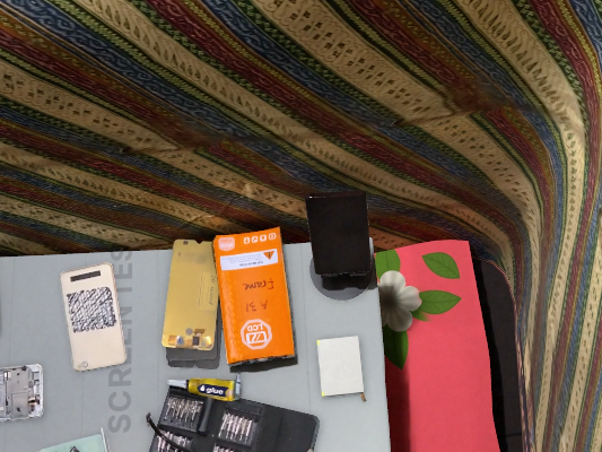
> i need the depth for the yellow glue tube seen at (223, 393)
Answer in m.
Roughly 1.38 metres.
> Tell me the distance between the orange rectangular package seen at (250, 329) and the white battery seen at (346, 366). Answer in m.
Roughly 0.13 metres.
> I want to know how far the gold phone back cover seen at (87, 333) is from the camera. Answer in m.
Roughly 1.41 metres.
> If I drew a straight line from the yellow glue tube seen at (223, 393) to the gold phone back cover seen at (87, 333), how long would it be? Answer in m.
Roughly 0.20 metres.
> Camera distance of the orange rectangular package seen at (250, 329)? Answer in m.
Roughly 1.37 metres.
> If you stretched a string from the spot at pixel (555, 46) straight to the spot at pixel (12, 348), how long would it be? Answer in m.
Roughly 0.79 metres.
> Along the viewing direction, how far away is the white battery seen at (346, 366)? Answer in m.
Roughly 1.39 metres.
